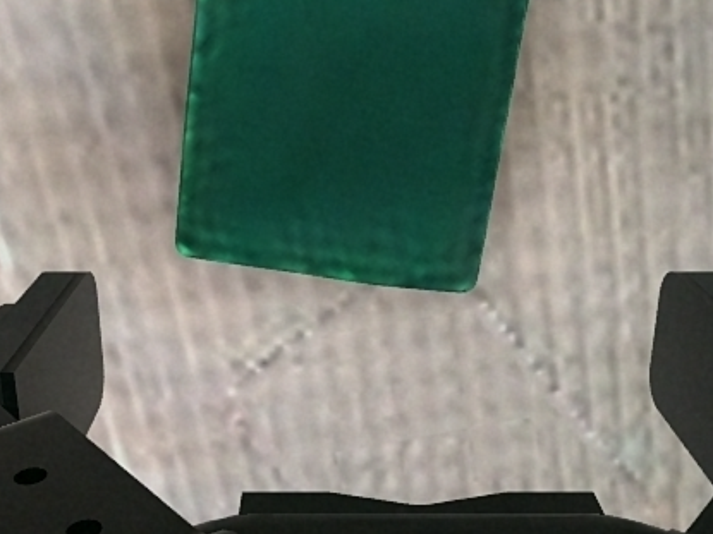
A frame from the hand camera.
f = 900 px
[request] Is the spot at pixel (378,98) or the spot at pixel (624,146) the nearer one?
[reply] the spot at pixel (378,98)
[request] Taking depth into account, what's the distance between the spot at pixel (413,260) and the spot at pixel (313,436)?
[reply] 7.1 centimetres
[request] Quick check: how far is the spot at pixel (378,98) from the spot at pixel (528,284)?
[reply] 7.2 centimetres
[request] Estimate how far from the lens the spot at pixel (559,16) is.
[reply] 20.9 centimetres
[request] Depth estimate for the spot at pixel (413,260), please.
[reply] 19.7 centimetres
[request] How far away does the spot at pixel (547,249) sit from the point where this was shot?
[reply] 22.9 centimetres
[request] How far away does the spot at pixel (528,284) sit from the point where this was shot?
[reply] 23.2 centimetres
